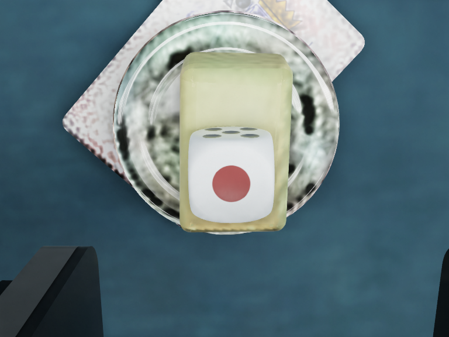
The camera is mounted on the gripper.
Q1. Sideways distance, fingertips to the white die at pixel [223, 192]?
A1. 0.7 cm left

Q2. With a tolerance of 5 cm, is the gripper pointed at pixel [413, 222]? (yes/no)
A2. no

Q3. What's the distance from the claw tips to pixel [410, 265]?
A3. about 12.4 cm

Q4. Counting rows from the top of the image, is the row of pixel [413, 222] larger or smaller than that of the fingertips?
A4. smaller

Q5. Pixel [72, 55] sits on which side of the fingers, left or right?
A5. left

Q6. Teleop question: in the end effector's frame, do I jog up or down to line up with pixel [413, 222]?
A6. down

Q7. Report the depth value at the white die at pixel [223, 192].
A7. about 10.2 cm

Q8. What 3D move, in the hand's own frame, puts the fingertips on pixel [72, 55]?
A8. 5.6 cm left, then 3.1 cm up, then 10.4 cm forward

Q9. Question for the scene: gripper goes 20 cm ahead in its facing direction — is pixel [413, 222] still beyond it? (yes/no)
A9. no

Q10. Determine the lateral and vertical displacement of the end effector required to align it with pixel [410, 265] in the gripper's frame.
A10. 6.0 cm right, then 4.2 cm down

